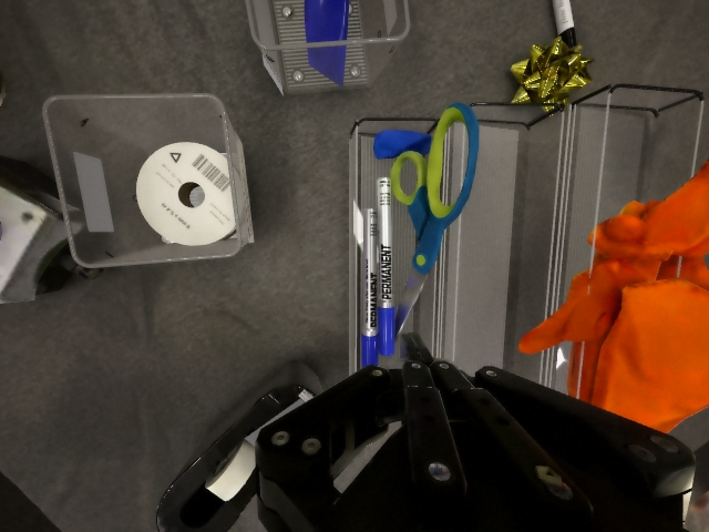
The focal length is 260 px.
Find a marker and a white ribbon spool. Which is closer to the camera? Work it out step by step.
Marker: at (370, 277), depth ≈ 23.9 cm
White ribbon spool: at (188, 166), depth ≈ 21.2 cm
Compare the depths: 21.2 < 23.9
Answer: white ribbon spool
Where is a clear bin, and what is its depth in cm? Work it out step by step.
Position in the image: (90, 194)
Edges: (141, 94), (155, 263)
Apparent size = √((155 − 141)² + (263 − 94)²) = 170 px
Physical size ≈ 10.2 cm
Distance = focal length × physical size ÷ apparent size = 260 × 10.2 ÷ 170 = 15.6 cm
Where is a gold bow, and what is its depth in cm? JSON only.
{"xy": [536, 80], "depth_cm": 24.1}
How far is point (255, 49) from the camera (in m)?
0.229
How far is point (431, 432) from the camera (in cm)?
7.3
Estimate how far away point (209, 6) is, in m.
0.224
